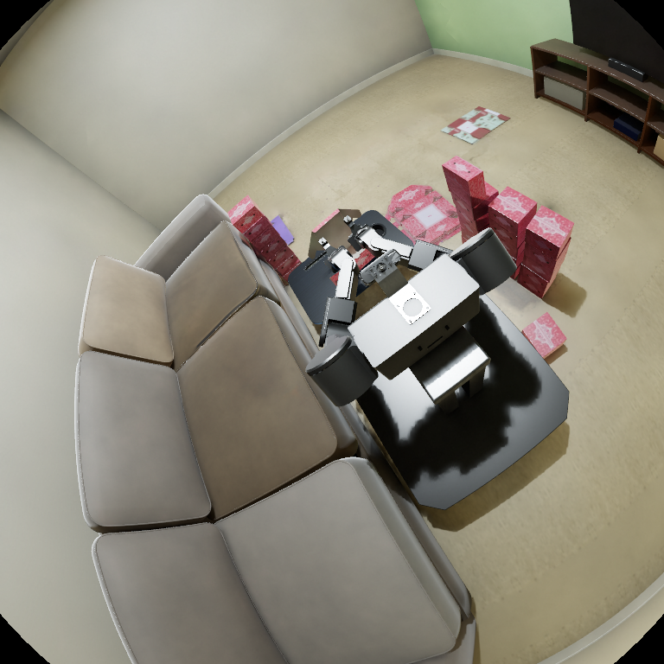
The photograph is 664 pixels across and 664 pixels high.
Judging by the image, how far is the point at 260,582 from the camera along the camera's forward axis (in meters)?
0.70

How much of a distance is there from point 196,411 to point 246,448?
1.006 feet

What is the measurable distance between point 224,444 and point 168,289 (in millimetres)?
1021

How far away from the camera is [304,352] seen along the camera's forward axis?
1083 mm

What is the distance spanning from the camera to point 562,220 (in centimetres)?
78.6

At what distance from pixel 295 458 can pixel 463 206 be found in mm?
1083

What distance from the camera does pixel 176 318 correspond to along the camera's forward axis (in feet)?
4.43

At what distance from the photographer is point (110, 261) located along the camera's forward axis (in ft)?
4.17

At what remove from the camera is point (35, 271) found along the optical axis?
1.02 metres

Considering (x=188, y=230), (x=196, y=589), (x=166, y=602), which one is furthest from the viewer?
(x=188, y=230)

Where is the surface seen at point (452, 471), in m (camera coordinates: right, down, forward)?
(0.378, 0.438, 0.820)

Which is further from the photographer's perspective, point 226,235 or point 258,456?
point 226,235

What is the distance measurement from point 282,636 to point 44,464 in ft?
3.33

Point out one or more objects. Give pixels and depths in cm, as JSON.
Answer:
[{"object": "red box", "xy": [469, 186], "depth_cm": 86.6}]

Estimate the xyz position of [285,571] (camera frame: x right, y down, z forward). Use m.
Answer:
(-0.138, 0.712, 0.689)

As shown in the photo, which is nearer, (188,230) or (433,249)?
(433,249)

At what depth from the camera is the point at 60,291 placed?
45.62 inches

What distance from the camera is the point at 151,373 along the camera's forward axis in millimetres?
1070
